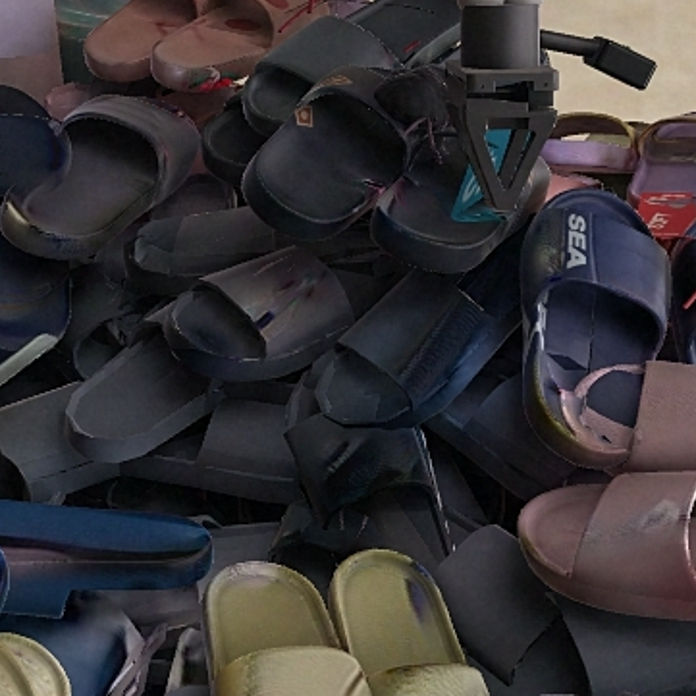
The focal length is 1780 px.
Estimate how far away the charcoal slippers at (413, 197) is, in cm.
148.9
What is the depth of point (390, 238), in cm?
133.8
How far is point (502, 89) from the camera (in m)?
1.330
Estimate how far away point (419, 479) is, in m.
1.323
